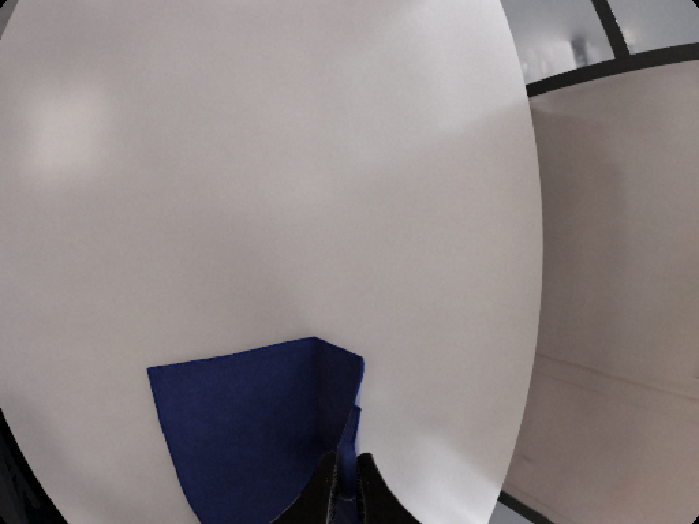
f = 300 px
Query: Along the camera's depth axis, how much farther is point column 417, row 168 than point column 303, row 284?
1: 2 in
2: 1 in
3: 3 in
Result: 1
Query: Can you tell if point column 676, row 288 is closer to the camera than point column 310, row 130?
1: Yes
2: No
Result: 2
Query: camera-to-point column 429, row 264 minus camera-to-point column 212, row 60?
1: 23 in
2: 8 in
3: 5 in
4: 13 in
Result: 3
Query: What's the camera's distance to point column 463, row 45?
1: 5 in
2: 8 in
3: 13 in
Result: 3
